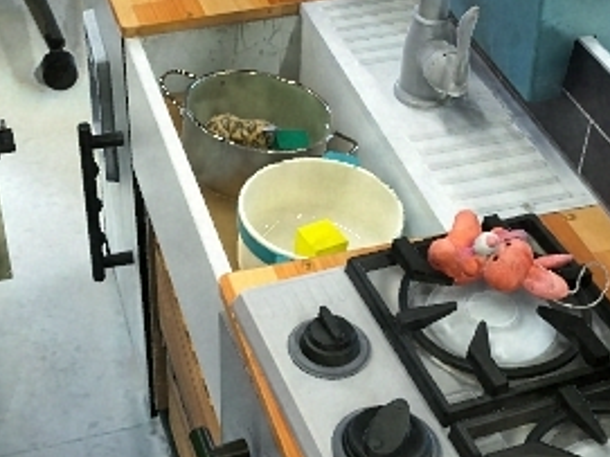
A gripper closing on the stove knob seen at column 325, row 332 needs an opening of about 0.03 metres.
